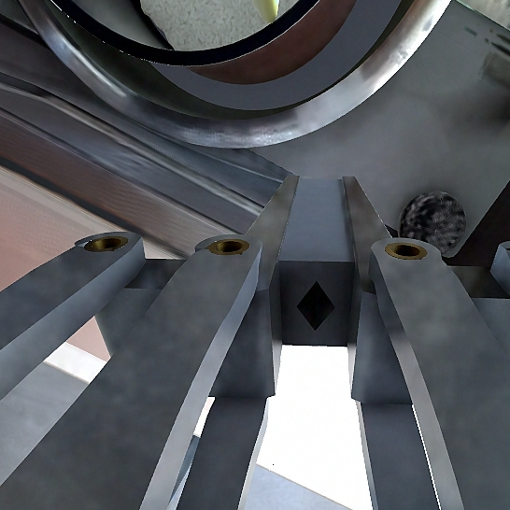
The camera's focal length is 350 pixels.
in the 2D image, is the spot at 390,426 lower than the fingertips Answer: Yes.
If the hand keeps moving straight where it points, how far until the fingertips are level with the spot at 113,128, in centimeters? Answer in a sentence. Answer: For the fingertips to be even with the spot at 113,128, the arm must advance 12.6 cm.
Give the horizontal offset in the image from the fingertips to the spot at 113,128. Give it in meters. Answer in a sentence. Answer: Measured sideways from the fingers, the position of the spot at 113,128 is 0.133 m left.
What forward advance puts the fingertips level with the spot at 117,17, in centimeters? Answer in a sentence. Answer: Moving straight along its axis, the tool tip reaches the level of the spot at 117,17 after 21.1 cm.
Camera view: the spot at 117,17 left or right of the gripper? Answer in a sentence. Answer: From the hand's current position, the spot at 117,17 is to the left.
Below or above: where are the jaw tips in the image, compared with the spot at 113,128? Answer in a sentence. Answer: The jaw tips appear below the spot at 113,128 in the image.
